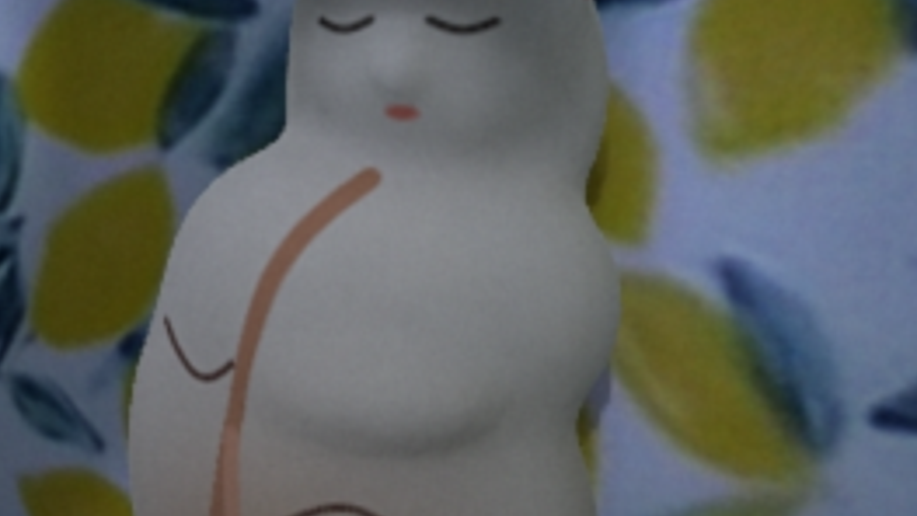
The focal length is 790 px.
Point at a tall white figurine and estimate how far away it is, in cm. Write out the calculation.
Location: (284, 486)
Edges: (146, 344), (609, 355)
Apparent span = sqrt((609 - 146)^2 + (355 - 344)^2) = 463 px
Physical span ≈ 8.2 cm
Distance = focal length * physical span / apparent span = 790 * 8.2 / 463 = 14.0 cm
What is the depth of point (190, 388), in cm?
14.0
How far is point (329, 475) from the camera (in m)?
0.13
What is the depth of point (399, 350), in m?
0.12
